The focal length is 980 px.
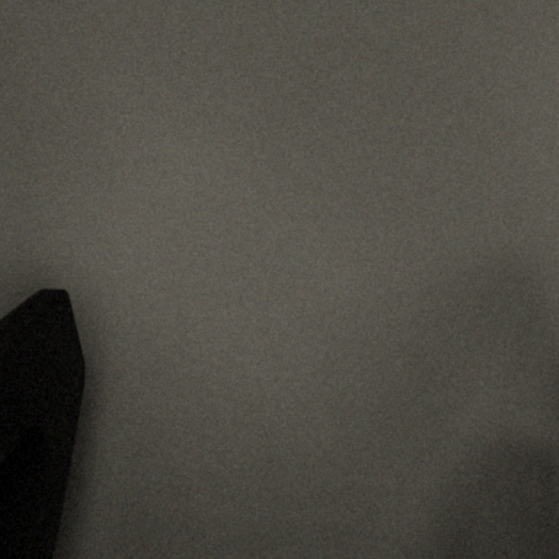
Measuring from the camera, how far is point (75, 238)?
0.134 metres

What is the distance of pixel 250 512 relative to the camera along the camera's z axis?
0.411ft

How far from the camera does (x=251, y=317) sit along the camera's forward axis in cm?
13.1

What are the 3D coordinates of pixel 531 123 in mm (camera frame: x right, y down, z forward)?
(37, -23, 138)

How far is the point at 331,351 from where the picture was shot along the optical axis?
13.0 centimetres

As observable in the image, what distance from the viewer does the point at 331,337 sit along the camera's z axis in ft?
0.429

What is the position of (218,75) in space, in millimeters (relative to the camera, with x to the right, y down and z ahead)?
(-9, -30, 140)

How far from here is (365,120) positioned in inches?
5.45

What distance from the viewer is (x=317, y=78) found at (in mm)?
140

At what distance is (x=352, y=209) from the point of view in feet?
0.443

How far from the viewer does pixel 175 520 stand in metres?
0.125
